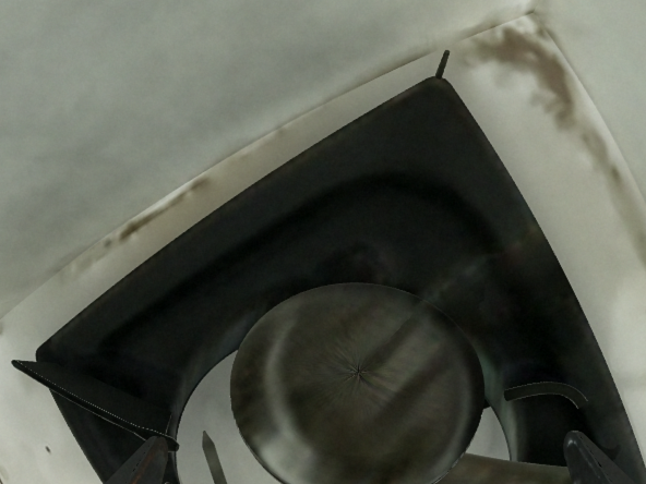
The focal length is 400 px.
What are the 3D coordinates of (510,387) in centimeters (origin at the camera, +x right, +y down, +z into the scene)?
(6.8, 5.4, 13.0)

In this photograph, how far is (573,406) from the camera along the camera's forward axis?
0.406ft

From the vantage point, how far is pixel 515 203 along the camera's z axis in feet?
0.414

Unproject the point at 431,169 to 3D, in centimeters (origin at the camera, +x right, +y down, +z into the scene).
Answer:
(3.6, -2.5, 13.2)

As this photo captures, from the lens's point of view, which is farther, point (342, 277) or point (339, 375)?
point (342, 277)

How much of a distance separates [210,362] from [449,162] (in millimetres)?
108

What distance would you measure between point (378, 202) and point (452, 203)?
26 millimetres

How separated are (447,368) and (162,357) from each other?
4.43 inches

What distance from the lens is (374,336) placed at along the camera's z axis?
0.115 metres

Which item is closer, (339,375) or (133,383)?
(339,375)

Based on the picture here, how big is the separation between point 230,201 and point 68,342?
10.0 cm

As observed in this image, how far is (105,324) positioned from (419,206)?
0.436 feet

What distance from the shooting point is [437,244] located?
13.9cm

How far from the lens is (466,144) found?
13.0 centimetres

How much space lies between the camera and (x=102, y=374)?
0.158 m

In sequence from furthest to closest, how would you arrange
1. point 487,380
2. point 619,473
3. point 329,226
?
point 329,226, point 487,380, point 619,473

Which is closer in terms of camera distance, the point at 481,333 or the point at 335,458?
the point at 335,458

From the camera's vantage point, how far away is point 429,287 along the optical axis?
13.9 cm

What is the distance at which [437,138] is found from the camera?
131 mm

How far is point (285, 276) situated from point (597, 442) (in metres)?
0.140

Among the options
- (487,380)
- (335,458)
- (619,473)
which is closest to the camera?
(619,473)

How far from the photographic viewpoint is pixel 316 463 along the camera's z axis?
0.287 feet

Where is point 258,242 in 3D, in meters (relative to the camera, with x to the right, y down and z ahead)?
(-0.023, 0.000, 0.143)
